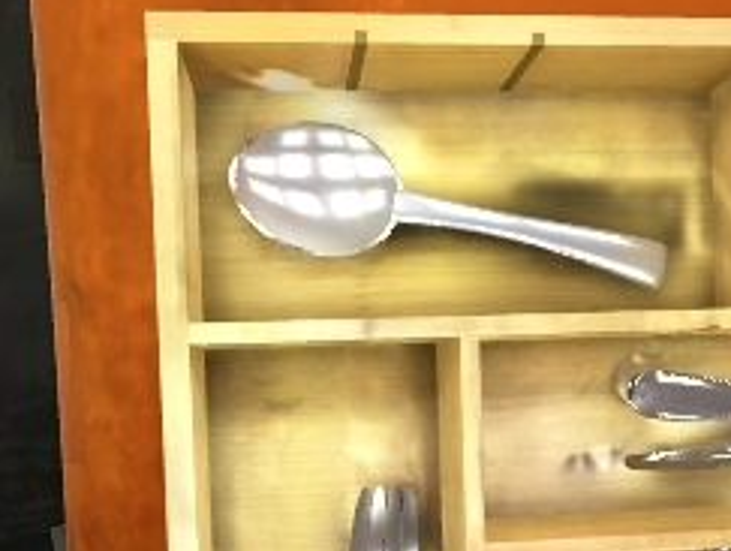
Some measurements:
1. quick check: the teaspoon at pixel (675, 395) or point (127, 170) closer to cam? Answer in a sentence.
For the teaspoon at pixel (675, 395) versus point (127, 170), closer to the camera is the teaspoon at pixel (675, 395).
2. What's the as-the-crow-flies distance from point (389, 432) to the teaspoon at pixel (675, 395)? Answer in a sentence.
The straight-line distance between point (389, 432) and the teaspoon at pixel (675, 395) is 0.095 m.
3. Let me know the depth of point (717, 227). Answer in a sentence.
From where the picture was taken, point (717, 227) is about 0.241 m away.
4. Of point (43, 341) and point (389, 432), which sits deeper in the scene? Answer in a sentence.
Between point (43, 341) and point (389, 432), the more distant from the lens is point (43, 341).
